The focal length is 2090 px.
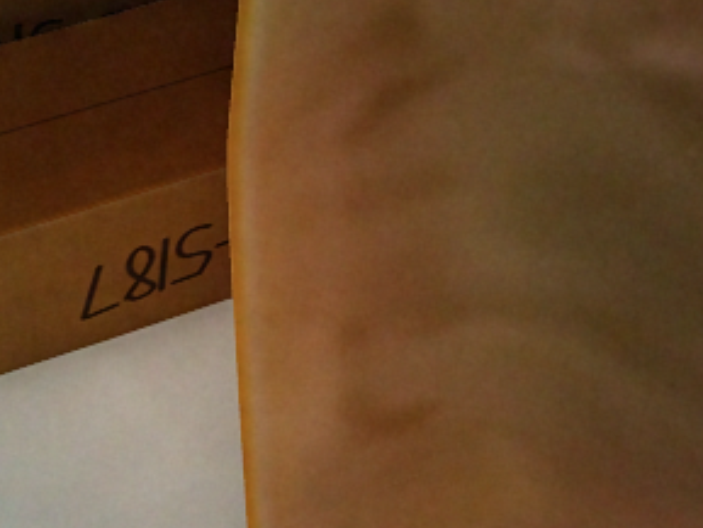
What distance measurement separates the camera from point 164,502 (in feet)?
1.927

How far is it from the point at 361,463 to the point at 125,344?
0.190m

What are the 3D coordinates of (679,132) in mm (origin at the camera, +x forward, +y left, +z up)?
(395, -61, 25)

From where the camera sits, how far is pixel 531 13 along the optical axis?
1.286 feet

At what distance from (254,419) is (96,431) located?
0.183 metres

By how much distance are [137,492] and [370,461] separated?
0.148 metres

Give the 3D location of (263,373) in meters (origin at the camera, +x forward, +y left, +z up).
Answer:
(0.424, 0.018, -0.022)

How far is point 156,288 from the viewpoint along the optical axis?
0.626 meters

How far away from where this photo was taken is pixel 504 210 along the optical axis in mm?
423

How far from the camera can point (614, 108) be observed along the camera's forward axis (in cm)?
39.9

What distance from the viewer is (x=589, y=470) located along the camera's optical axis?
459 millimetres

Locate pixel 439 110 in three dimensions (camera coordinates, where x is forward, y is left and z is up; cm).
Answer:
(40.3, -1.7, 2.9)

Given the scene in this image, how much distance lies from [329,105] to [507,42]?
0.036 metres

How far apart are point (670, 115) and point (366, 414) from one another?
98 mm

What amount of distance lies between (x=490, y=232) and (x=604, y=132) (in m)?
0.037

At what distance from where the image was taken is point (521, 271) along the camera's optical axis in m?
0.433

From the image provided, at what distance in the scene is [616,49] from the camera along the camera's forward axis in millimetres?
392

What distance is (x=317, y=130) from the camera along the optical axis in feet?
1.282
